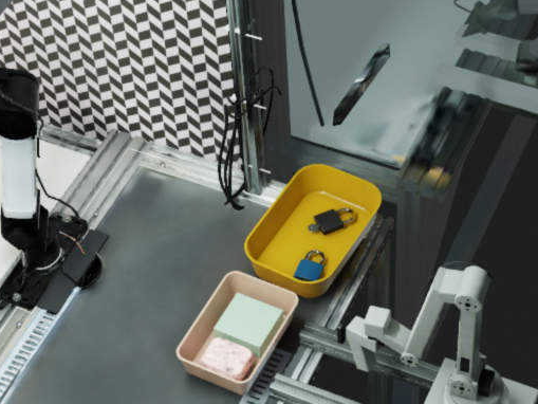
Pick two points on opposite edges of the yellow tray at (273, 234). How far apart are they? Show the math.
Physical size ≈ 16.1 cm
Edges: (274, 201), (350, 254)
Size in pixels = √((350 − 274)² + (254 − 201)²) = 93 px
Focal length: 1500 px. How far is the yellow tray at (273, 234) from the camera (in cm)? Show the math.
Depth = focal length × physical size / size in pixels = 1500 × 16.1 / 93 = 259.7 cm
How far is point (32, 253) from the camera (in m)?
2.488
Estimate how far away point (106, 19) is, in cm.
254.2
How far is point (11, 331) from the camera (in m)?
2.453
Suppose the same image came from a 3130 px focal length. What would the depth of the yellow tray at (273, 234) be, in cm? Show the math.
Depth = focal length × physical size / size in pixels = 3130 × 16.1 / 93 = 541.9 cm
